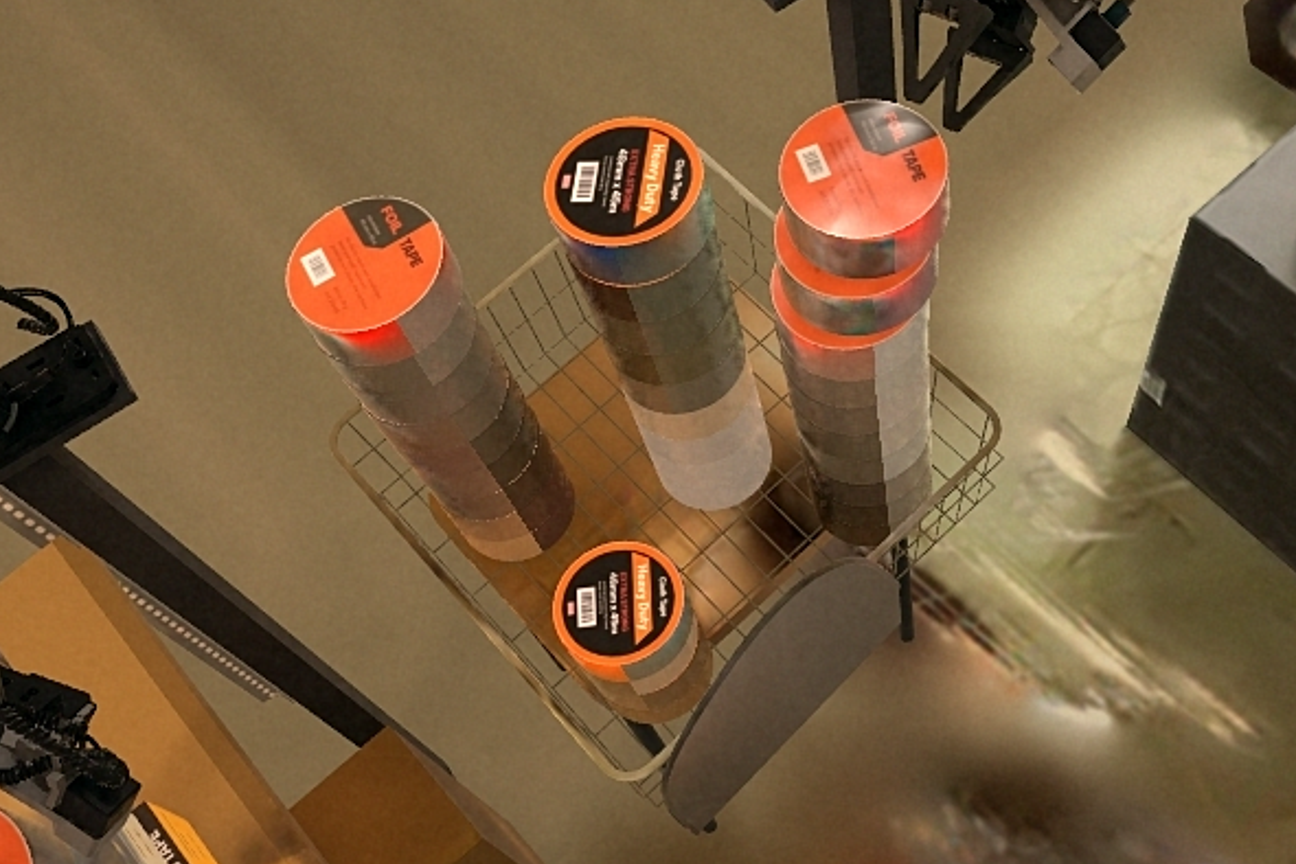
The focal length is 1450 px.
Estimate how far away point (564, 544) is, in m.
1.543
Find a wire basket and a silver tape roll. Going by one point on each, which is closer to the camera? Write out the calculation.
Wire basket: at (483, 623), depth ≈ 137.0 cm
Silver tape roll: at (884, 169), depth ≈ 107.5 cm
Comparison: 107.5 < 137.0
Closer to the camera: silver tape roll
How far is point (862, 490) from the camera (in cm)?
137.5
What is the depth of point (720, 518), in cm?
153.6
